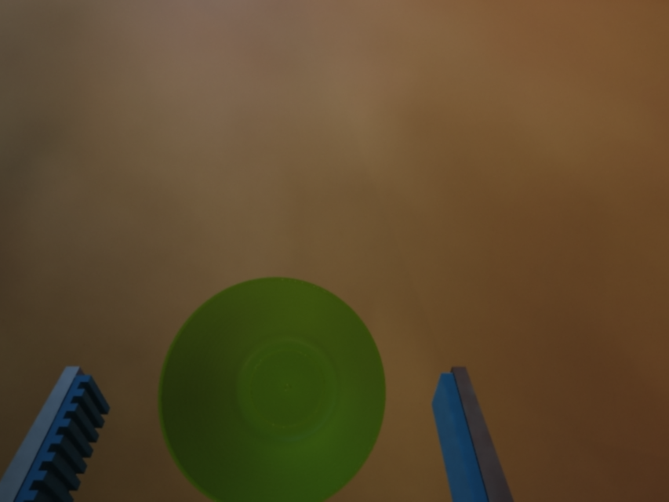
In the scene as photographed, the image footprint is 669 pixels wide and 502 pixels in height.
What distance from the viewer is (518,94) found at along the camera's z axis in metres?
0.28

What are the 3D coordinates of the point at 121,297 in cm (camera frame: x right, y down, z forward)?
(-11.5, 2.5, 23.1)

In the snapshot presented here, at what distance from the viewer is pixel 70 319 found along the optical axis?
0.743 ft

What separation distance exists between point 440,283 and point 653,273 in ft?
0.39

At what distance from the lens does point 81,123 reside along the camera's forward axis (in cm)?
26.2

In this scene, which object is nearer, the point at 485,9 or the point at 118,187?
the point at 118,187

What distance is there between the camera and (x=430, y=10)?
0.981 feet

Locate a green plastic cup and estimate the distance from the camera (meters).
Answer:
(236, 382), 0.219 meters

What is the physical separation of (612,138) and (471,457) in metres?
0.25

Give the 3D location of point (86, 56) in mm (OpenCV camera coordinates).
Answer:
(-161, -126, 276)

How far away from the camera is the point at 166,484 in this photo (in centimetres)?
20.6

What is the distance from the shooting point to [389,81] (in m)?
0.28

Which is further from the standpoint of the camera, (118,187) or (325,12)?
(325,12)

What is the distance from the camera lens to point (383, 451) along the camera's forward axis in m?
0.21

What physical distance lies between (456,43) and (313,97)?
10.4cm

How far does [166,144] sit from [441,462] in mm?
232

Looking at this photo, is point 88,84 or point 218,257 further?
point 88,84

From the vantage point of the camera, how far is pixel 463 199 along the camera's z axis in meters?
0.26
